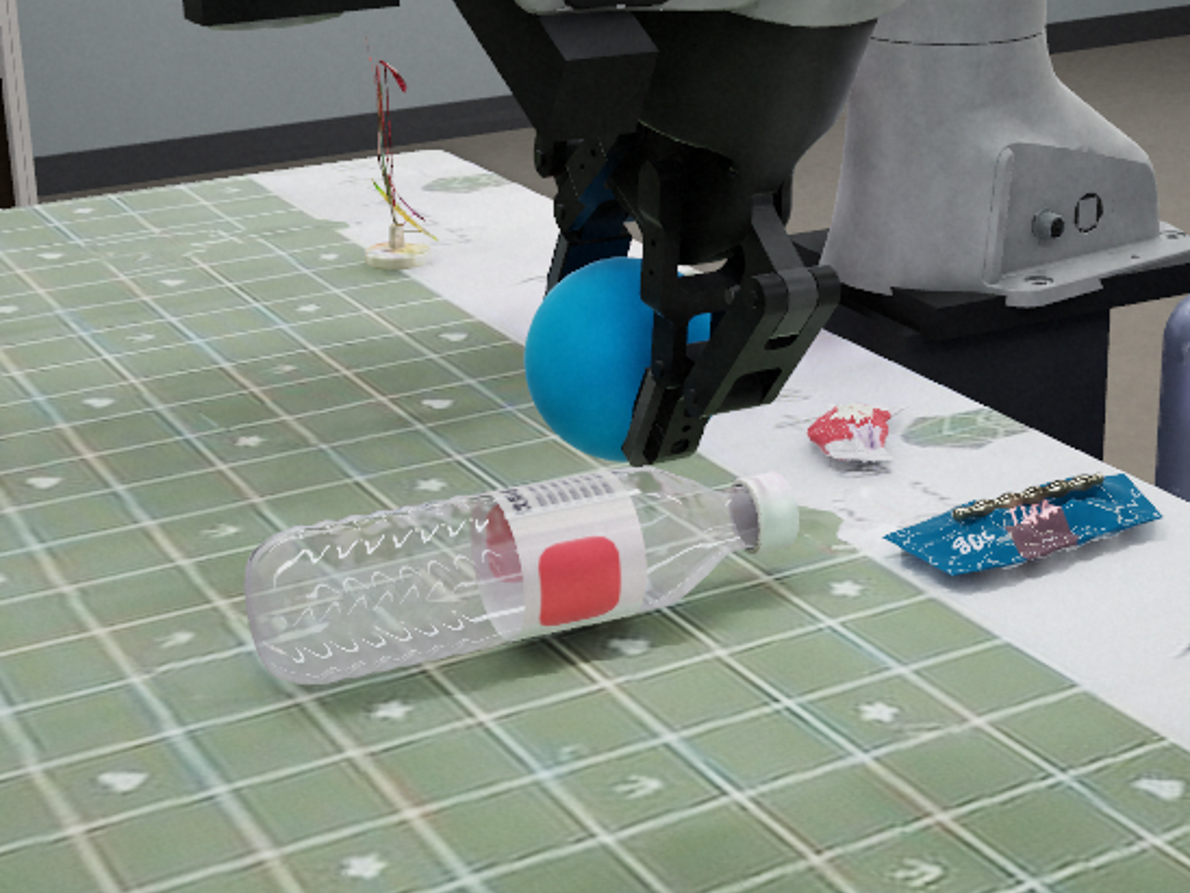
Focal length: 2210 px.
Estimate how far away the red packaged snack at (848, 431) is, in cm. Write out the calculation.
Actual span ~ 3.8 cm
Edges: (808, 428), (887, 434)
Apparent span = sqrt((887 - 808)**2 + (434 - 428)**2) = 79 px
Depth = focal length * actual span / apparent span = 2210 * 3.8 / 79 = 106.3 cm
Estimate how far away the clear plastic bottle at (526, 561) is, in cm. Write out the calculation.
Actual span ~ 20.5 cm
Edges: (247, 617), (757, 515)
Apparent span = sqrt((757 - 247)**2 + (617 - 515)**2) = 520 px
Depth = focal length * actual span / apparent span = 2210 * 20.5 / 520 = 87.1 cm
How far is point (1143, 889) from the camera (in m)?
0.69
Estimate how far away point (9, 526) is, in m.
0.97
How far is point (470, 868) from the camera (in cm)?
70.3
